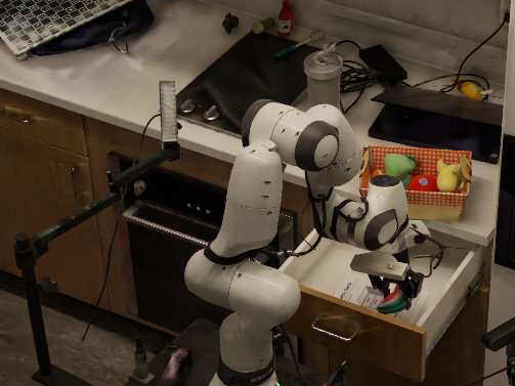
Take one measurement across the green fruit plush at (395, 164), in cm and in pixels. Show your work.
True span ≈ 7.7 cm
Edges: (384, 163), (414, 168)
Span in the image = √((414 − 384)² + (168 − 163)²) = 30 px
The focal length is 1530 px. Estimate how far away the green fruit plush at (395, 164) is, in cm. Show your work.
Distance from the camera = focal length × true span / span in the image = 1530 × 7.7 / 30 = 392.7 cm
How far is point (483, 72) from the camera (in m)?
4.16
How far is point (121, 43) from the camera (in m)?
4.36
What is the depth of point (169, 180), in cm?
410.1
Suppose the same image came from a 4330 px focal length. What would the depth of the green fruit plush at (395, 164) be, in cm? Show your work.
Distance from the camera = focal length × true span / span in the image = 4330 × 7.7 / 30 = 1111.4 cm
